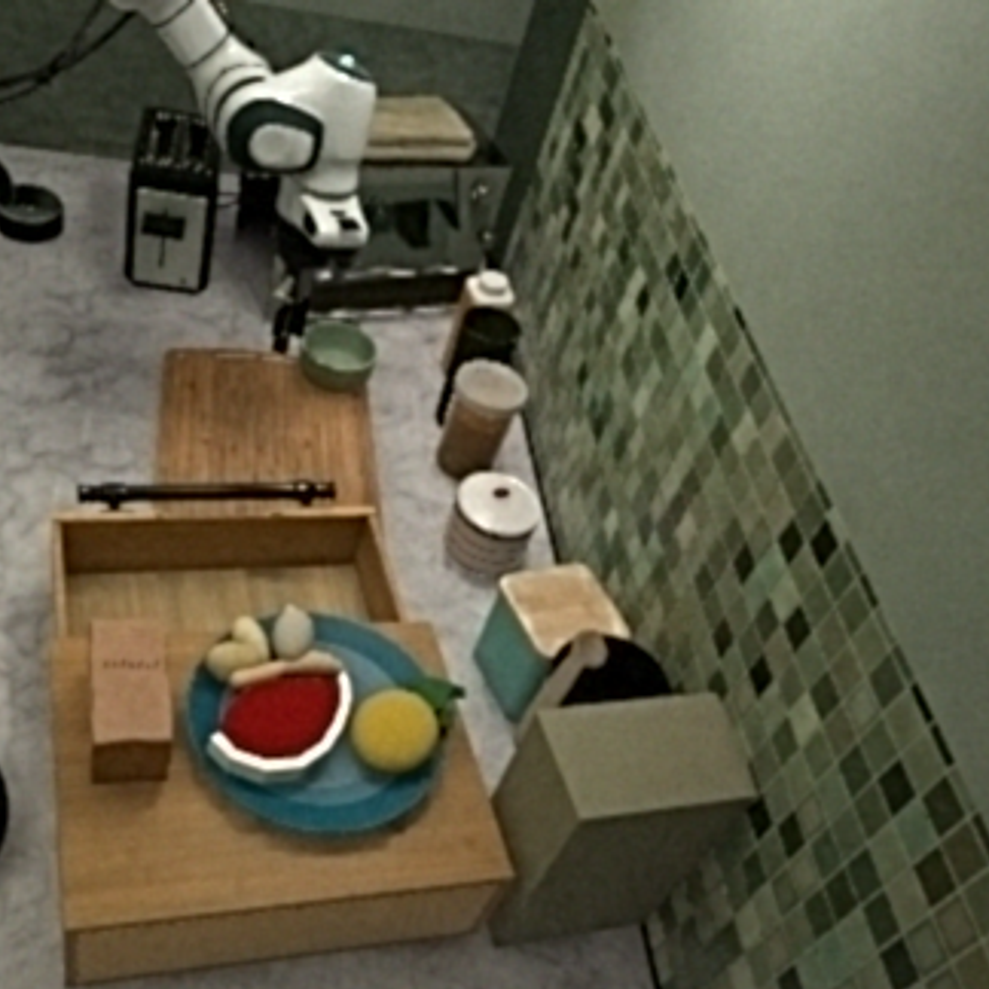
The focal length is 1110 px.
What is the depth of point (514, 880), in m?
1.052
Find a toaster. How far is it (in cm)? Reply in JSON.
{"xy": [172, 233], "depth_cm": 159.1}
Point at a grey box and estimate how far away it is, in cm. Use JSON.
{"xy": [605, 844], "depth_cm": 96.9}
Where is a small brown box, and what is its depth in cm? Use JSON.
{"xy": [120, 718], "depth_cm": 97.0}
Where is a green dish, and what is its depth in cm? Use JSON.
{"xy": [349, 358], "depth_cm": 167.2}
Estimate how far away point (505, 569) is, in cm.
143.6
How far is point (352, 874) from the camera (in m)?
0.994
